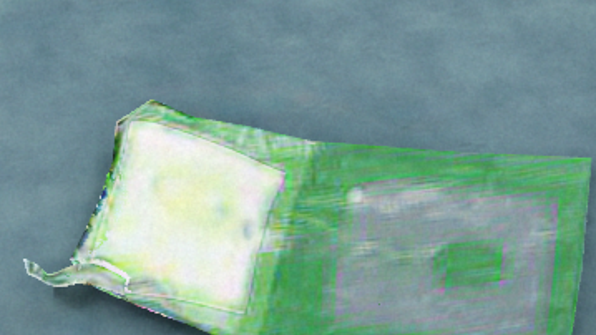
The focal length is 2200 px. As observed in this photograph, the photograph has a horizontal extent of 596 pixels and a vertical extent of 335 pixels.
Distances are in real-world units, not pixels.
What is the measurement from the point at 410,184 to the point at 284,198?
54 mm

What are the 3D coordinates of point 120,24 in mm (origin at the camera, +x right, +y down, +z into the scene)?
(-83, -67, 1031)

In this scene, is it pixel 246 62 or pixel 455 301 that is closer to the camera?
pixel 455 301

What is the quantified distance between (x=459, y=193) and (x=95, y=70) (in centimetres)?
19.0

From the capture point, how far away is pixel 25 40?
102.4cm

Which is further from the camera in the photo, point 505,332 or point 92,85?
point 92,85

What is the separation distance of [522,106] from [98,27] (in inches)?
8.10

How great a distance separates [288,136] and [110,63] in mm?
109

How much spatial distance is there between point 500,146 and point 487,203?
0.140ft

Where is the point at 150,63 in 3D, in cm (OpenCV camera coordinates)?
(-6.7, -4.7, 100.4)

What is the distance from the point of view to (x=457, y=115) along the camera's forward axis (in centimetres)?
96.3

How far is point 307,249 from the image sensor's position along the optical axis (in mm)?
885

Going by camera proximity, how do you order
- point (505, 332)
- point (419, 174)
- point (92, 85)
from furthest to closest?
point (92, 85) > point (419, 174) > point (505, 332)

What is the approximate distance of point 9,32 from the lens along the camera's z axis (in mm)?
1030

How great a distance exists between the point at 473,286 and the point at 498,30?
0.600ft

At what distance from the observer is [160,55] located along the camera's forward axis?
1009 mm

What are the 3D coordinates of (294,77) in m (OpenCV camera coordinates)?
(-0.001, -0.041, 0.990)

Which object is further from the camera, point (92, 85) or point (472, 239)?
point (92, 85)

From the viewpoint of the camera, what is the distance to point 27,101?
98.5 cm

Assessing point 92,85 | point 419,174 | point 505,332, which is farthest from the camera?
point 92,85

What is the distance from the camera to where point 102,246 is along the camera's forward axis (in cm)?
88.0

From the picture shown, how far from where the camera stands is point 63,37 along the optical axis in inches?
40.33

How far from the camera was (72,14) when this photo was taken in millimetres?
1039
